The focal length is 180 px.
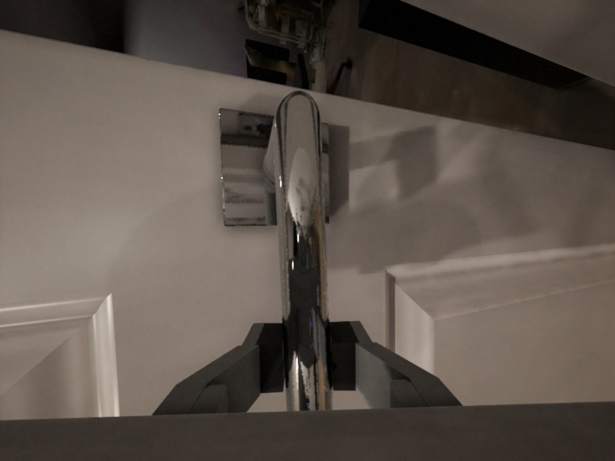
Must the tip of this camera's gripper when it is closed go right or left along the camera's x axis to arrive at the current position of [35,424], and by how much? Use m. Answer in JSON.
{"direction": "left", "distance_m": 0.046}

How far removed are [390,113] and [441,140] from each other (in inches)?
2.21

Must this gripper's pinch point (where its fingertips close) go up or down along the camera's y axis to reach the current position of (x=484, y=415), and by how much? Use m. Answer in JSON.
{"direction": "up", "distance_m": 0.016}

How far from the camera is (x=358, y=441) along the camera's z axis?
27 mm

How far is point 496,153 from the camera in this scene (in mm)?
177

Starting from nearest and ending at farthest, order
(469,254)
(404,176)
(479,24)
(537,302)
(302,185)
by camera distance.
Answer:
(302,185) → (479,24) → (404,176) → (469,254) → (537,302)

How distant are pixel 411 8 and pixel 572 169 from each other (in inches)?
15.10

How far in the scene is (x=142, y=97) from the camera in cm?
9.7

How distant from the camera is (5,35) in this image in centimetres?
8.2

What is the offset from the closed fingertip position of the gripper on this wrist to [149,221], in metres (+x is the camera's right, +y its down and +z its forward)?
(-0.088, -0.054, 0.017)

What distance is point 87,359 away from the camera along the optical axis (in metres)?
0.10

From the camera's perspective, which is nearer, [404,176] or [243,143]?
[243,143]

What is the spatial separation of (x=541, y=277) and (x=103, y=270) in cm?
41.0

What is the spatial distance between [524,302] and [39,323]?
40.2 centimetres

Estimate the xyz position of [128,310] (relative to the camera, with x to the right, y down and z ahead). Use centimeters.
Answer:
(-9.9, 4.4, 9.8)

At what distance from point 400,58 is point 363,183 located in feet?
5.22

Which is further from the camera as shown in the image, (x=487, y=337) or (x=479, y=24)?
(x=487, y=337)

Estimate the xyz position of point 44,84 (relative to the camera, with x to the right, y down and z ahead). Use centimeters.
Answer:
(-12.7, -7.1, 8.6)

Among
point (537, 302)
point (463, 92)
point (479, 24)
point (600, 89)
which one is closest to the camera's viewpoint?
point (479, 24)

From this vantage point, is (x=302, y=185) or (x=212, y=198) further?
(x=212, y=198)

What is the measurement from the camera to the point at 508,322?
19.3 cm

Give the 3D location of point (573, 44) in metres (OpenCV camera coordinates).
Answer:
(0.142, -0.100, 0.095)

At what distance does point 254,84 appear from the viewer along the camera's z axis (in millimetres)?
113

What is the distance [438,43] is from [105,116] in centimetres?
62.9

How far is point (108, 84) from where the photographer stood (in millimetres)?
93

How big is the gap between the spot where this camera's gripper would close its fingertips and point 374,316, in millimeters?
84

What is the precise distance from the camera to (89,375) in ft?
0.33
